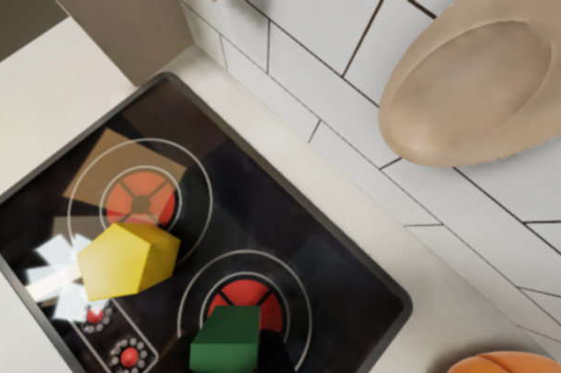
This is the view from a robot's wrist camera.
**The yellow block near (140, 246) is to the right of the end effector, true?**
no

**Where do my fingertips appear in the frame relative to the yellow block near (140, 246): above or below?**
below

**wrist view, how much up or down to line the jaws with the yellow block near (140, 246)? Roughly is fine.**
5 cm up

